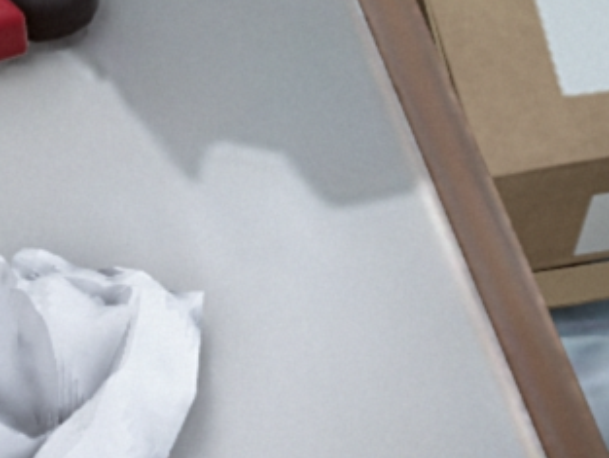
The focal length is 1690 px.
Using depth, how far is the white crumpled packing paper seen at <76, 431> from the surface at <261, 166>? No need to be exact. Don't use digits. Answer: Ten centimetres
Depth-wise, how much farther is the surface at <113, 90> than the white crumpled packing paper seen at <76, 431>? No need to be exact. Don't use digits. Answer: Eight centimetres
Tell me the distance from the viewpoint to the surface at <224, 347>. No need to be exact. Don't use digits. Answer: Forty-one centimetres
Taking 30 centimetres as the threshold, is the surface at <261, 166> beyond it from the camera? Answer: Yep
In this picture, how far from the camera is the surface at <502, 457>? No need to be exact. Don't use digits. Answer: Forty-one centimetres
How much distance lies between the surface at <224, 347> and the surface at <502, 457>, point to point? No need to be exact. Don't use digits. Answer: Seven centimetres
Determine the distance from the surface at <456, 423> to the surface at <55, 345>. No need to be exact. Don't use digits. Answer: Ten centimetres
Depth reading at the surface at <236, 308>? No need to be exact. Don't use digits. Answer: Forty-two centimetres
